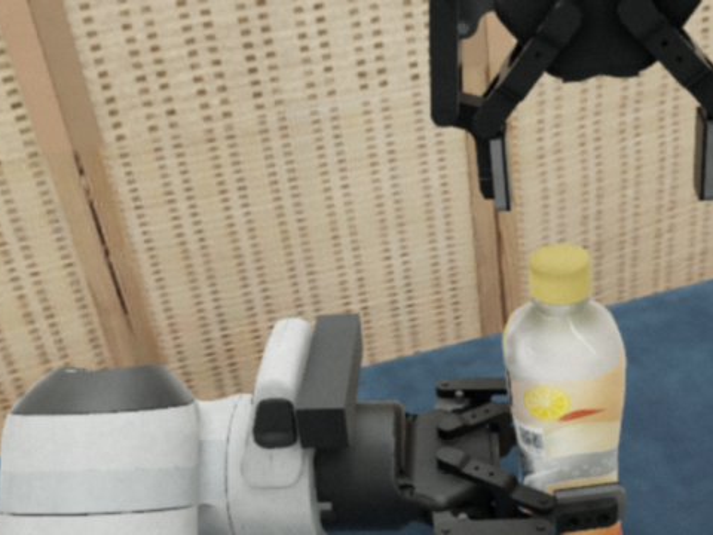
- How far off is the bottle located at (585, 375) from whoever took this picture?
[A] 16.6 inches
[B] 9.9 inches
[C] 27.8 inches
- A
- How far off is the point at (618, 370) from whoever took this picture?
[A] 9.7 inches
[B] 16.7 inches
- B
- How far off is the point at (259, 214) from whoever took this picture?
[A] 41.7 inches
[B] 80.3 inches
- A
